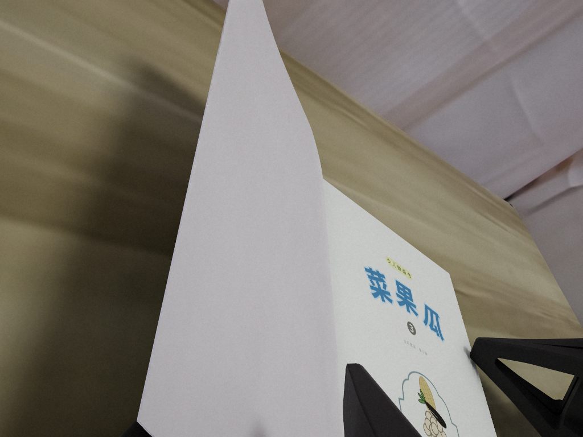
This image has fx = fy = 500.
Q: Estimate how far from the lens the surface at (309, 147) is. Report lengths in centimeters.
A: around 26.0 centimeters
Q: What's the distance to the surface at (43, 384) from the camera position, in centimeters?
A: around 13.3 centimeters
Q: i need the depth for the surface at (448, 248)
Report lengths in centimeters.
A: around 42.3 centimeters
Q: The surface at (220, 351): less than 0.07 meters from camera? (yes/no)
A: no
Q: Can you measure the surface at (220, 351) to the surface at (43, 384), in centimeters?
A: around 6.3 centimeters
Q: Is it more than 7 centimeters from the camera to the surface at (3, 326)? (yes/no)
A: yes
